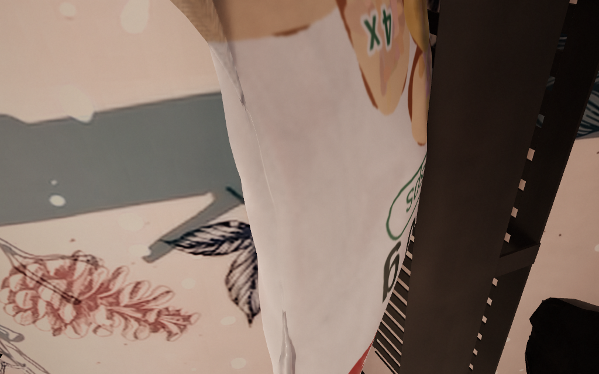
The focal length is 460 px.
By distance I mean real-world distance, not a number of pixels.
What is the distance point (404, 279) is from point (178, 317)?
0.241m

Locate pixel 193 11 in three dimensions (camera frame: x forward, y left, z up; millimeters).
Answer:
(64, 15, 24)

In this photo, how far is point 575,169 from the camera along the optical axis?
0.382 m

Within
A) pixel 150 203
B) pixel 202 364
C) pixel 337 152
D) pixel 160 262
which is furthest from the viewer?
pixel 202 364

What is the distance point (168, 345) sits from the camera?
0.459 metres

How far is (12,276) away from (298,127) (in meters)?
0.401

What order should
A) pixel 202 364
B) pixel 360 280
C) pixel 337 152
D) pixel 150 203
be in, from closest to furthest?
pixel 337 152 < pixel 360 280 < pixel 150 203 < pixel 202 364

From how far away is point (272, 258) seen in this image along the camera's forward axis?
92 millimetres

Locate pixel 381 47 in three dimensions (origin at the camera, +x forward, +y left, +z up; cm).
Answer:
(9.0, -1.6, 2.7)

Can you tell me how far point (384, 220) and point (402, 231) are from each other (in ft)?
0.046

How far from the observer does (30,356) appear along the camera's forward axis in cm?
44.5

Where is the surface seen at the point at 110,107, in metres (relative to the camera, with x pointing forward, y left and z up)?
(0.308, 0.126, 0.053)

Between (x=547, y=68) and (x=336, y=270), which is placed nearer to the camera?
(x=336, y=270)

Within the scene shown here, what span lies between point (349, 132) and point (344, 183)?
10mm

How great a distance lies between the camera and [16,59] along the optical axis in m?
0.284

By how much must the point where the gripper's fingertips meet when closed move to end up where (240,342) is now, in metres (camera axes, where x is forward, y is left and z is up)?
(0.389, 0.055, -0.133)

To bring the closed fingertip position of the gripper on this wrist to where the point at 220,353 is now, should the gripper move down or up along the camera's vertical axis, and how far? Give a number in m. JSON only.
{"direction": "down", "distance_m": 0.146}

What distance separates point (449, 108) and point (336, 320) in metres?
0.067

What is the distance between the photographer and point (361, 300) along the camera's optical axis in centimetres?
12.2

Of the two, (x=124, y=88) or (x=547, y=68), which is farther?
(x=124, y=88)

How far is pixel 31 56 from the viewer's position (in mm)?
283

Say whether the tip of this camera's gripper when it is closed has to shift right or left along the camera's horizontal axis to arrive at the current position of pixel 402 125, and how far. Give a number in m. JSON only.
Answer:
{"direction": "right", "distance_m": 0.030}

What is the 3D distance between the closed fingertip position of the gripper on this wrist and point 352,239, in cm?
3.2

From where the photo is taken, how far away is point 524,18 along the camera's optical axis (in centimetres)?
12.2

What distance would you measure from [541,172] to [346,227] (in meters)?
0.113

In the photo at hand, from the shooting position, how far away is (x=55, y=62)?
0.940 feet
